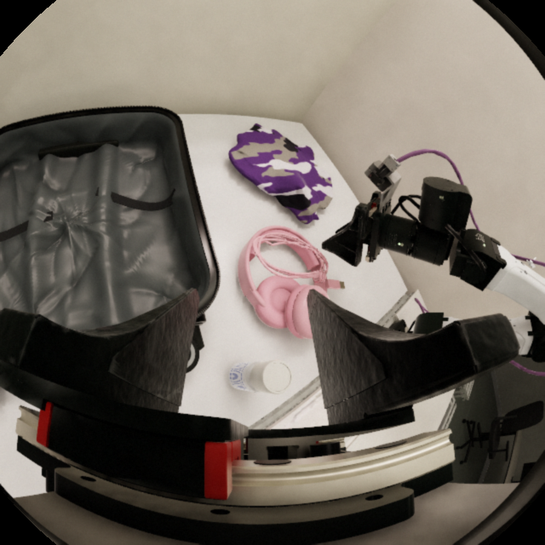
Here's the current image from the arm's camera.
[request] how far between the pink headphones near column 283, row 301 and the white bottle near column 238, row 370
Use centimeters. Format: JSON
[reply] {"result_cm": 14.2}
[request] camera to point column 289, row 345 distance pls
Use centimeters. Format: JSON
[reply] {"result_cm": 41.3}
[request] Between the white bottle near column 238, row 370 and point column 235, row 142, what's closest to the camera? Format: JSON
[reply] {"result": "white bottle near column 238, row 370"}
[request] Tell me: the purple camouflage folded clothing near column 267, row 163 or point column 334, row 286, which is nearer the camera? Format: JSON
[reply] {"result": "point column 334, row 286"}
[request] Estimate depth: the pink headphones near column 283, row 301. Use centimeters. Format: JSON
[reply] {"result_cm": 39.8}
